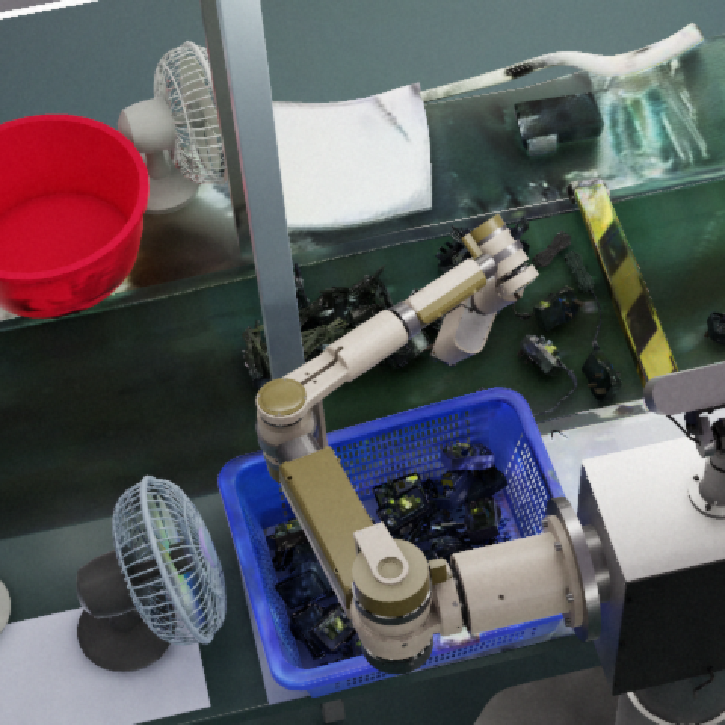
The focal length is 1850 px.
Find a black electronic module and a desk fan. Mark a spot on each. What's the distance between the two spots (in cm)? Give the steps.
Black electronic module: pixel (598, 379), depth ≈ 287.5 cm
Desk fan: pixel (123, 600), depth ≈ 253.2 cm
Offset in the image plane ≈ 75.3 cm
Depth offset = 287.5 − 253.2 = 34.3 cm
Distance = √(offset in the image plane² + depth offset²) = √(75.3² + 34.3²) = 82.7 cm
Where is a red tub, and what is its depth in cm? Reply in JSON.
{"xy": [18, 222], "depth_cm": 313.5}
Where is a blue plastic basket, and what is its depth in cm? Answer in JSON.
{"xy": [488, 410], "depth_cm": 272.6}
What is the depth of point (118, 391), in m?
2.939
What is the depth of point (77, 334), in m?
3.012
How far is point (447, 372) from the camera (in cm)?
293.5
